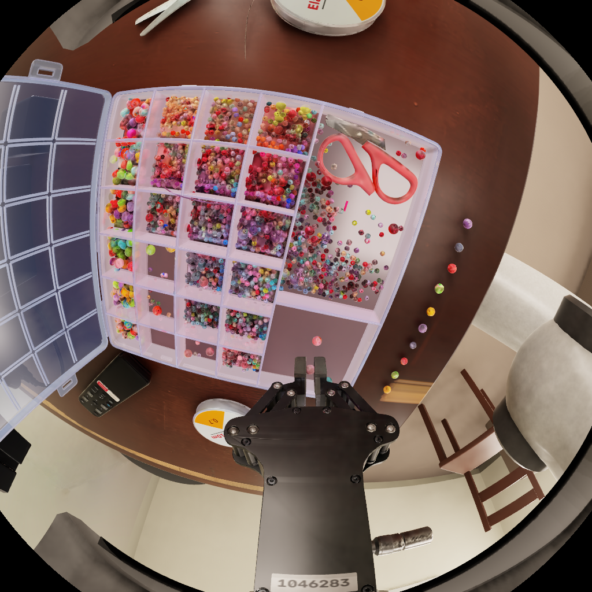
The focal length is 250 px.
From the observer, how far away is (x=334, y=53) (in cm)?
9.6

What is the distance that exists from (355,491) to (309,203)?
0.145 meters

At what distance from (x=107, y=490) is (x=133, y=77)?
138.0cm

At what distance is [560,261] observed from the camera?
0.891 meters

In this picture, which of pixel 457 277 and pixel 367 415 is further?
pixel 457 277

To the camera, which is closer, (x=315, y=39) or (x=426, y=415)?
(x=315, y=39)

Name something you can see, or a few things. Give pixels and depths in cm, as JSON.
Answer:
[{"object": "clear plastic bead organizer", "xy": [56, 207], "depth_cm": 9.1}]

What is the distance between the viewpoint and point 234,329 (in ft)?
0.554

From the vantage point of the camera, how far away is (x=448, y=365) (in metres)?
1.185

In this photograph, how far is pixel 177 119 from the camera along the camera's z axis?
11.2cm

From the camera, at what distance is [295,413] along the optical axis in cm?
12.4

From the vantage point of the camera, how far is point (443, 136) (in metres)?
0.115

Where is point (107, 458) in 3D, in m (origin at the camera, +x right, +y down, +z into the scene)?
(-0.806, 0.695, 0.705)

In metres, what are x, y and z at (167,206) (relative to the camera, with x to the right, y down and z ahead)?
(-0.078, -0.055, 0.133)

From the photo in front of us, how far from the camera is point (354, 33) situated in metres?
0.088

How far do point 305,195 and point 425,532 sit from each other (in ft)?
0.580

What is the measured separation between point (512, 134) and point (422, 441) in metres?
2.048

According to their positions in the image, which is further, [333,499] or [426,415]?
[426,415]
